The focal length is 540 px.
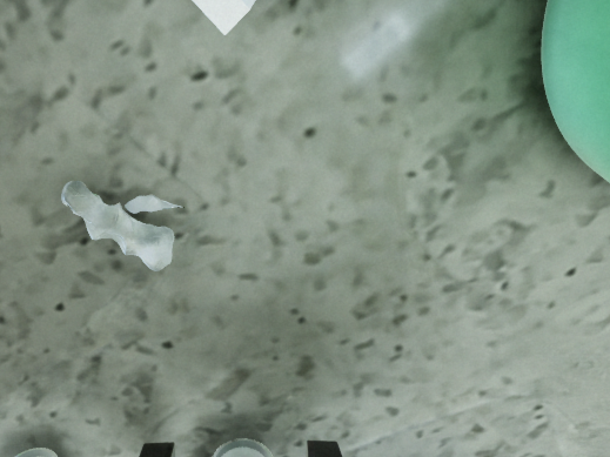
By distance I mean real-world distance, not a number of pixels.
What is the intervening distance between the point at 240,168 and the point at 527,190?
58 millimetres

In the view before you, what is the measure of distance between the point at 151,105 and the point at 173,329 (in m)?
0.05

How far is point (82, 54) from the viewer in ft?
0.30

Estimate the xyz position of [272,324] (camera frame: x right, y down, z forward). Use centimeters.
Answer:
(-0.8, 2.2, 12.6)

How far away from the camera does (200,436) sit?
0.465 feet

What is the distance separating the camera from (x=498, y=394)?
0.470ft

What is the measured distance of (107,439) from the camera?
14.0 cm

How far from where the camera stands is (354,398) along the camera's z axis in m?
0.14

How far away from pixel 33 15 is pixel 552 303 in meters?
0.12

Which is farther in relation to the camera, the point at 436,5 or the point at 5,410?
the point at 5,410

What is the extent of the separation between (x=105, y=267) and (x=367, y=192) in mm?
58

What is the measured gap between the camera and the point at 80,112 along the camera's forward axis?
0.319 feet

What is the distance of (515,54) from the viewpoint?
0.10 metres

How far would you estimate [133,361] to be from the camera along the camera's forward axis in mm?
127

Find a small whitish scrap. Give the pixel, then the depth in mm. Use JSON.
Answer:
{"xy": [156, 250], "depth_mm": 108}

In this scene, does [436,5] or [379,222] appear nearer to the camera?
[436,5]

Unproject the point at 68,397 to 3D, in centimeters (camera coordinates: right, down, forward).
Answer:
(-5.9, 4.2, 13.1)
